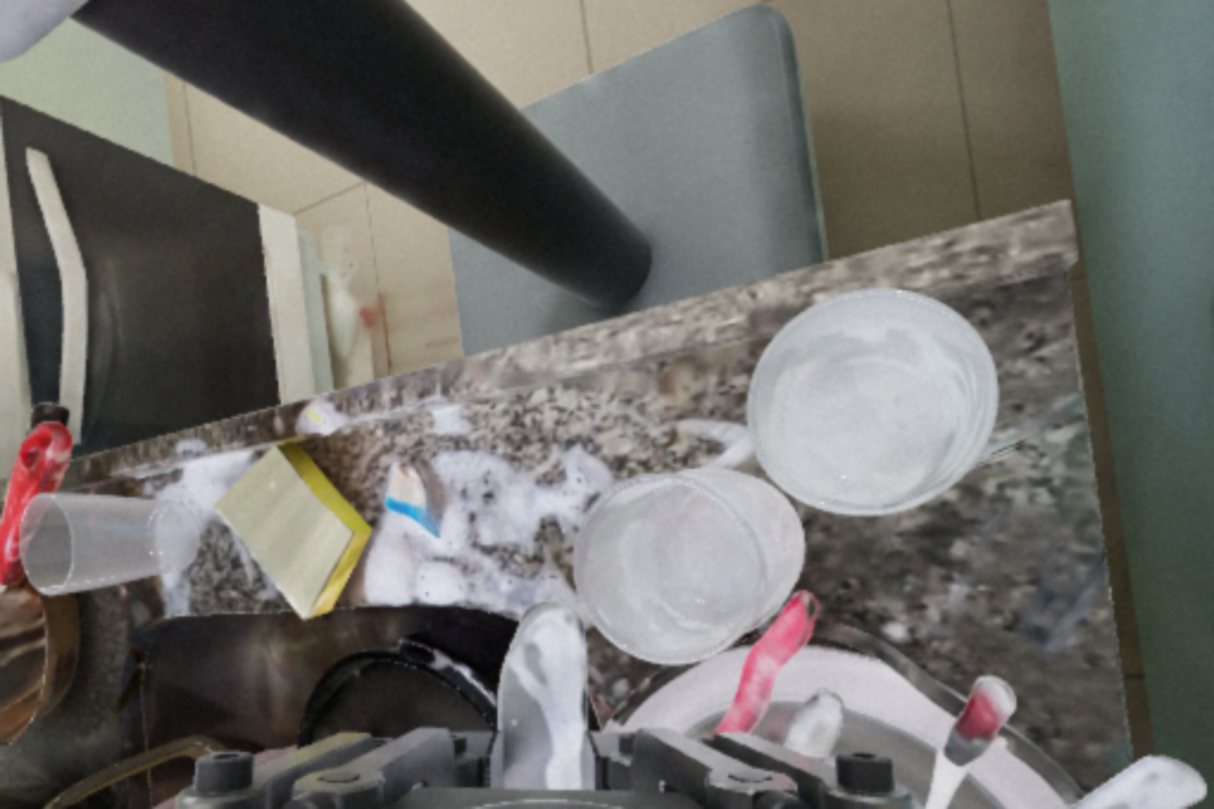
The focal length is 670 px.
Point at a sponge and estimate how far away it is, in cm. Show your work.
Location: (310, 550)
Opposite edges: (258, 565), (340, 495)
Size in pixels = sqrt((340 - 258)**2 + (565 - 495)**2) = 108 px
Physical size ~ 7.5 cm
Depth = focal length * physical size / size in pixels = 670 * 7.5 / 108 = 46.5 cm
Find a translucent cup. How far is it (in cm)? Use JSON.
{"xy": [834, 412], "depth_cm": 27.4}
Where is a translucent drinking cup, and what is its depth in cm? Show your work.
Location: (165, 536)
Opposite edges: (109, 495), (109, 585)
Size in pixels = 585 - 495 = 90 px
Physical size ~ 6.2 cm
Depth = focal length * physical size / size in pixels = 670 * 6.2 / 90 = 46.2 cm
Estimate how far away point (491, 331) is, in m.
1.10
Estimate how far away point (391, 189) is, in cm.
58.1
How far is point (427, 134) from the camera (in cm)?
52.8
